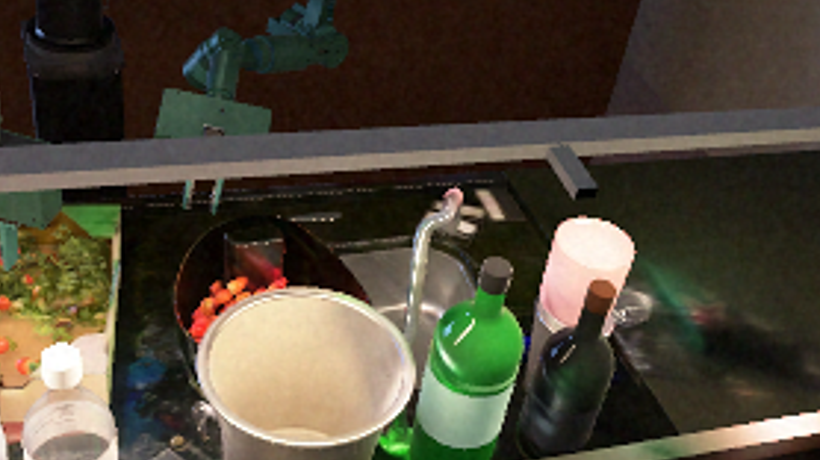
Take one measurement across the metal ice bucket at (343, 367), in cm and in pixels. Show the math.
Real span ~ 23.5 cm
Edges: (192, 411), (415, 373)
Span in the image = sqrt((415 - 192)**2 + (411 - 373)**2) = 226 px
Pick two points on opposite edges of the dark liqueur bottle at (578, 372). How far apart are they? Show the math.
Real span ~ 8.8 cm
Edges: (537, 359), (609, 383)
Span in the image = sqrt((609 - 537)**2 + (383 - 359)**2) = 76 px
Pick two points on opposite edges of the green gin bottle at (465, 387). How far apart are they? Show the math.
Real span ~ 9.8 cm
Edges: (423, 377), (510, 399)
Span in the image = sqrt((510 - 423)**2 + (399 - 377)**2) = 90 px
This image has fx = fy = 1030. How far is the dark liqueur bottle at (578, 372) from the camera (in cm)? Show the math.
Distance = focal length * real span / span in the image = 1030 * 8.8 / 76 = 119.3 cm
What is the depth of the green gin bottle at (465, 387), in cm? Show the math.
Distance = focal length * real span / span in the image = 1030 * 9.8 / 90 = 112.2 cm
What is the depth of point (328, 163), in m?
0.829
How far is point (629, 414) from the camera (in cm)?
137.8
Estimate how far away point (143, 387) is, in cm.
128.3
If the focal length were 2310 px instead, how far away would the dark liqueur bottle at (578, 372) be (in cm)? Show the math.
Distance = focal length * real span / span in the image = 2310 * 8.8 / 76 = 267.5 cm
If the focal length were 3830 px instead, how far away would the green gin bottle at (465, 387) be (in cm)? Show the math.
Distance = focal length * real span / span in the image = 3830 * 9.8 / 90 = 417.0 cm
